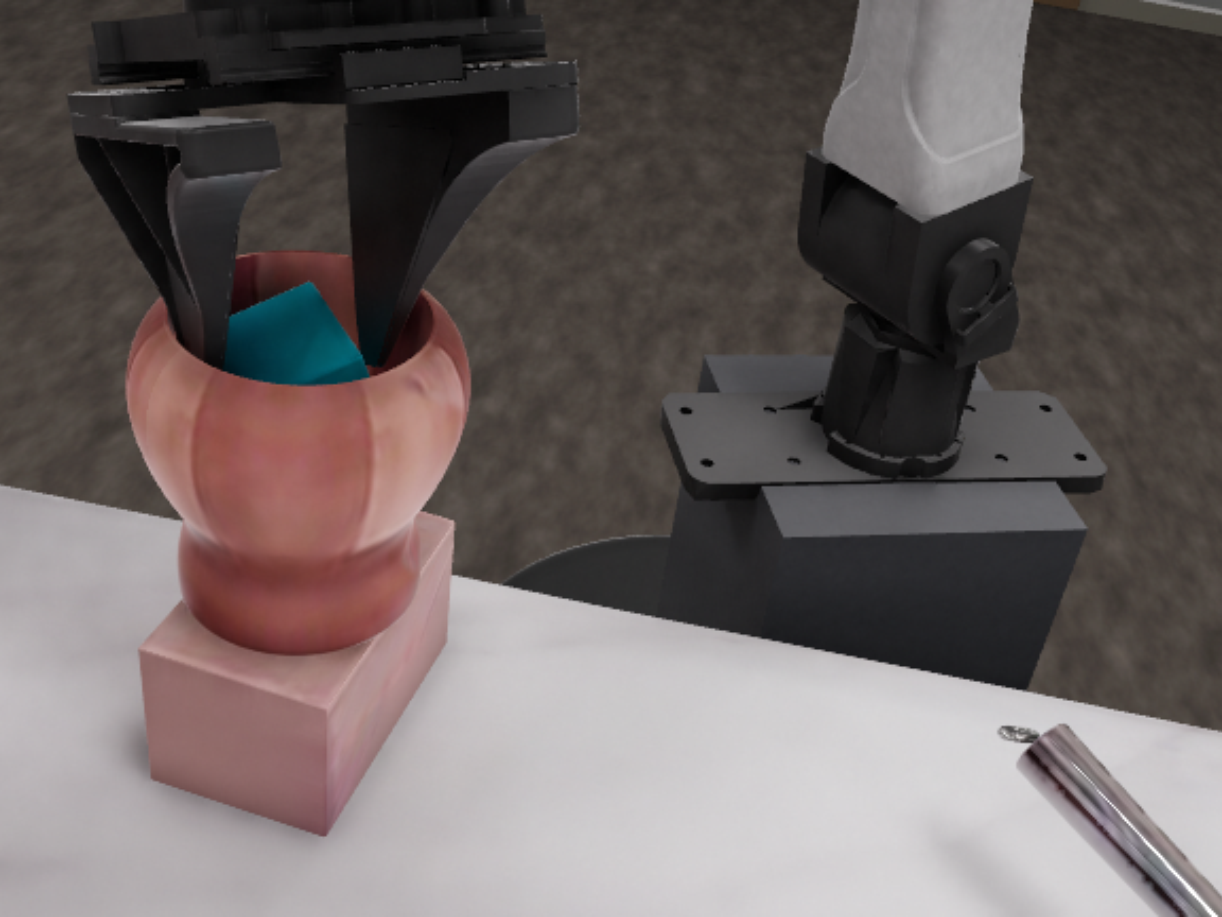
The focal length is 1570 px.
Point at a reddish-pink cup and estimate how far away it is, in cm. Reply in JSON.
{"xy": [319, 531], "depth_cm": 43.4}
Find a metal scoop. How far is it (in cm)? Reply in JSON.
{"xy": [1061, 754], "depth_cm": 46.1}
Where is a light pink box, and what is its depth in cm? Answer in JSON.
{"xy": [276, 756], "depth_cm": 47.3}
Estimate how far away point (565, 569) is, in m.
1.400
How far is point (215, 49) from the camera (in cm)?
33.6
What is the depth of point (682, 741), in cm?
54.3
